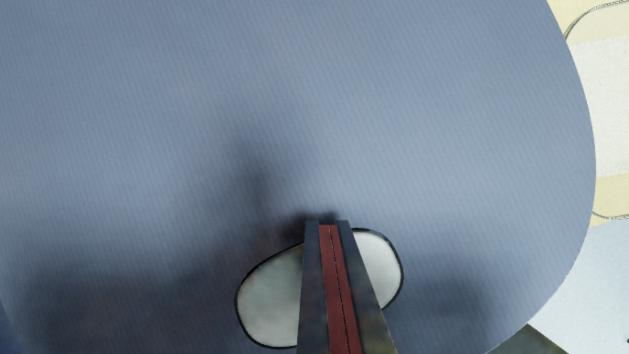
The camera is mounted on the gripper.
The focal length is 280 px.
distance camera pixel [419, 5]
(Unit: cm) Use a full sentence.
Measured from the camera, pixel [419, 5] is 9.8 centimeters away.
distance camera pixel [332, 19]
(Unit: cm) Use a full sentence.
Measured from the camera, pixel [332, 19] is 9.6 centimeters away.
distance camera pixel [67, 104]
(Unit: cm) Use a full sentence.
Measured from the camera, pixel [67, 104] is 9.6 centimeters away.
